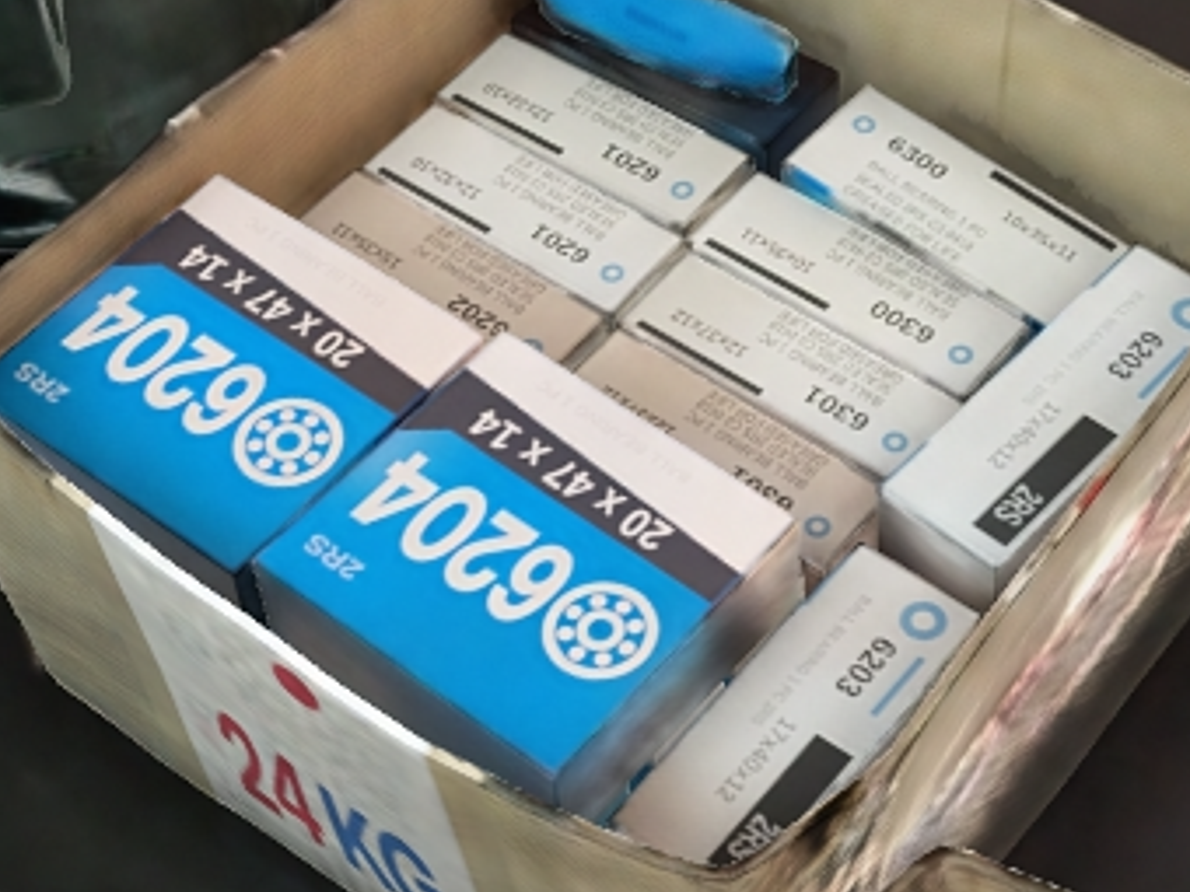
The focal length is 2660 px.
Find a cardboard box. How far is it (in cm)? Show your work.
Pixel: (999, 57)
Opposite edges: (235, 70), (1103, 730)
Apparent size = √((1103 − 235)² + (730 − 70)²) = 1090 px
Actual size ≈ 15.0 cm
Depth = focal length × actual size / apparent size = 2660 × 15.0 / 1090 = 36.6 cm
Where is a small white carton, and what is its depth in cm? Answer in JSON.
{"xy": [820, 274], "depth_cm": 37.5}
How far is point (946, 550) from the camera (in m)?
0.337
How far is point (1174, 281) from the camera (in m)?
0.362
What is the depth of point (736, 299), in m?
0.372
